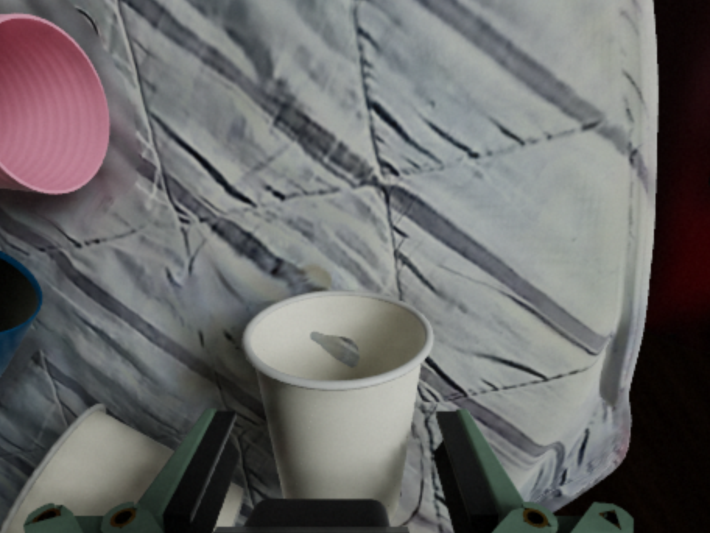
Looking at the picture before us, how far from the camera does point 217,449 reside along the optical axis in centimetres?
14.4

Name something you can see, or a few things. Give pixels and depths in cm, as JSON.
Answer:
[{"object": "white paper cup", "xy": [341, 416], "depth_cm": 14.2}]

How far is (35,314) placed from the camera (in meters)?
0.198

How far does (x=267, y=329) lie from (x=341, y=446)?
57 mm

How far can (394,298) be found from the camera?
0.621ft

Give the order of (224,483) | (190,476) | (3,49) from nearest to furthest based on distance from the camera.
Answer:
(190,476) < (224,483) < (3,49)

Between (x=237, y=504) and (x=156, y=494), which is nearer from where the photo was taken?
(x=156, y=494)

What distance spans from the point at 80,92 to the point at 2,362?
126mm

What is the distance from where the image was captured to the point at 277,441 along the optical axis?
0.161m

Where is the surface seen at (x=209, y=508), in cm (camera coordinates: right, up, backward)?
(-4.7, -7.8, -13.9)

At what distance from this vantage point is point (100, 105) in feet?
0.618

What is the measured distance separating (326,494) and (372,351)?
0.209 feet

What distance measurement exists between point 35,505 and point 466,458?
16.9 centimetres

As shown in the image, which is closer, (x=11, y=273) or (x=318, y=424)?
(x=318, y=424)

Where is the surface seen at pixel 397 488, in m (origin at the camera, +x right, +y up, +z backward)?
(0.017, -0.090, -0.176)

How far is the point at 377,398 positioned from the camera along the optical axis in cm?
14.2

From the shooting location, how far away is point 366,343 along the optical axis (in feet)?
0.659

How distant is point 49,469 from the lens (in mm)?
177
